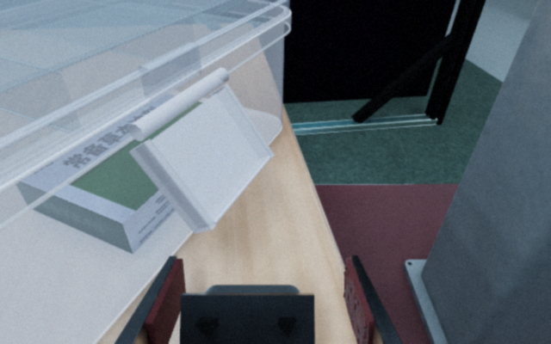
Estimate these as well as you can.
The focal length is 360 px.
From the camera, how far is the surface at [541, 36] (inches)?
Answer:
11.9
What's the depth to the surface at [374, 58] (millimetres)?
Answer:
1605
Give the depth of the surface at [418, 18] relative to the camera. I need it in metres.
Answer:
1.541
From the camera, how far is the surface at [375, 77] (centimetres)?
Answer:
166.6
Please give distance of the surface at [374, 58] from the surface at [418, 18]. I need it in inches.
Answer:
9.5
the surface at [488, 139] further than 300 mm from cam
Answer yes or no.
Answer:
yes
